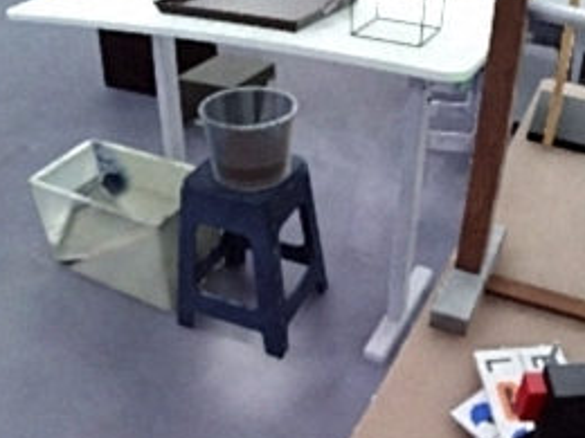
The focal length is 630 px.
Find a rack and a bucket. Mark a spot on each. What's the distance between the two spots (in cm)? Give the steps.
Rack: pixel (500, 99), depth ~ 45.6 cm
Bucket: pixel (257, 162), depth ~ 143.6 cm
Difference across the image ~ 33.3 cm
Depth difference = 143.6 - 45.6 = 98.0 cm
Straight-line distance = sqrt(difference across the image**2 + depth difference**2) = sqrt(33.3**2 + 98.0**2) = 103.5 cm
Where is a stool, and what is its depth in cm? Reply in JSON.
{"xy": [255, 210], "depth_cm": 146.1}
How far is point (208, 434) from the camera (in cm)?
145.0
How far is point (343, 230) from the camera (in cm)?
215.9
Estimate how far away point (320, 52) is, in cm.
105.0
